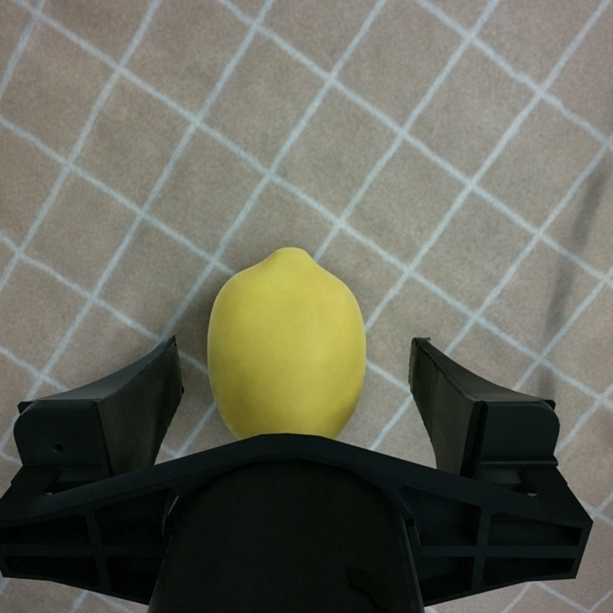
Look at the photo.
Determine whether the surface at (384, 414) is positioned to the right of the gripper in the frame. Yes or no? yes
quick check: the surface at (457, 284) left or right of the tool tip right
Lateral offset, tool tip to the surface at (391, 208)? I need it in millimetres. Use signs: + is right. +44
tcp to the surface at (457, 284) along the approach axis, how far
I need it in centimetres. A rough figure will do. 4
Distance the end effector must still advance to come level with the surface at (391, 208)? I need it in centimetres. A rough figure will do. 4
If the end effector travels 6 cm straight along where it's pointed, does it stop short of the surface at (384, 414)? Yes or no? no
